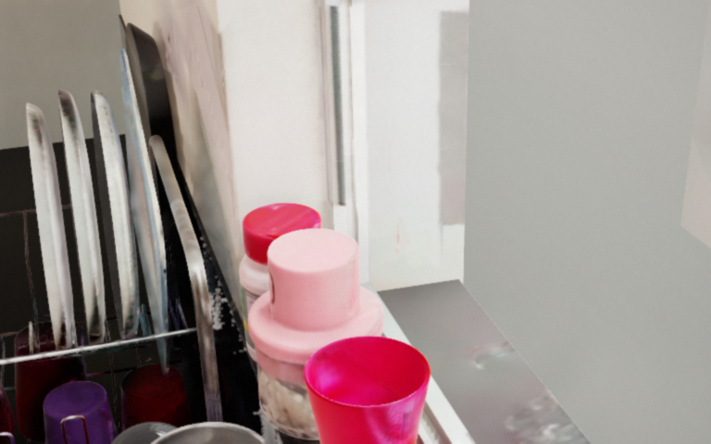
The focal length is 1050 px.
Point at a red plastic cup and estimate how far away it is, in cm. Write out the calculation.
Position in the image: (372, 402)
Edges: (307, 389), (427, 389)
Apparent size = 427 - 307 = 120 px
True size ≈ 6.7 cm
Distance from the camera = focal length * true size / apparent size = 1050 * 6.7 / 120 = 58.6 cm
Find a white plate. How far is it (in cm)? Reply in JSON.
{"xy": [117, 210], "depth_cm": 79.7}
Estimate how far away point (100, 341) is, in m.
0.858
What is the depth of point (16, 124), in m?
1.693
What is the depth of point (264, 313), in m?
0.682
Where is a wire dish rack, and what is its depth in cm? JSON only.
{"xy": [189, 235], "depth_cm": 83.5}
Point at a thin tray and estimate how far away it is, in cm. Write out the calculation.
Position in the image: (157, 289)
Edges: (119, 53), (165, 331)
Apparent size = sqrt((165 - 119)^2 + (331 - 53)^2) = 282 px
True size ≈ 23.3 cm
Distance from the camera = focal length * true size / apparent size = 1050 * 23.3 / 282 = 86.8 cm
